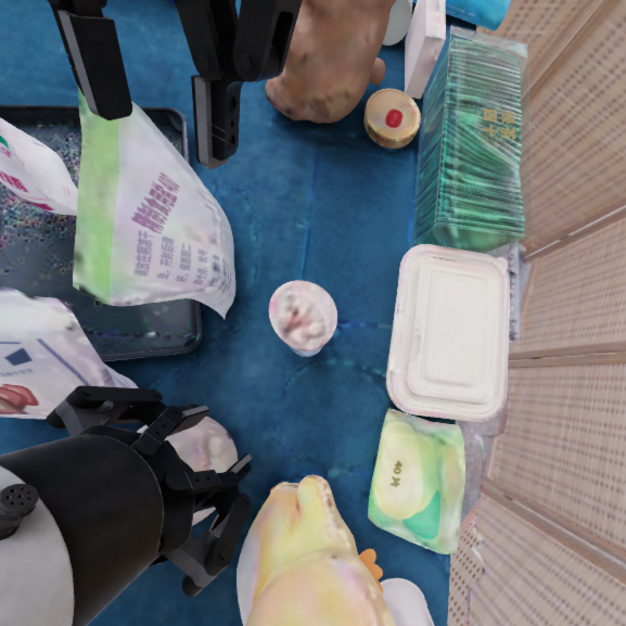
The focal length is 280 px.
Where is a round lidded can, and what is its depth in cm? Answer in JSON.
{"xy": [391, 127], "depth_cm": 36.1}
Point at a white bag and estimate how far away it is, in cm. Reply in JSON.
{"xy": [118, 252], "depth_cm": 19.8}
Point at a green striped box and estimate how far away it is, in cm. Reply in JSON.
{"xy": [455, 160], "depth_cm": 30.0}
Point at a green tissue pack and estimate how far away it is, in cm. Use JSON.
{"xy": [421, 447], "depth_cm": 29.9}
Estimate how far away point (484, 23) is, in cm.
40.4
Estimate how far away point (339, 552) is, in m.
0.20
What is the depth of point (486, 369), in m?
0.29
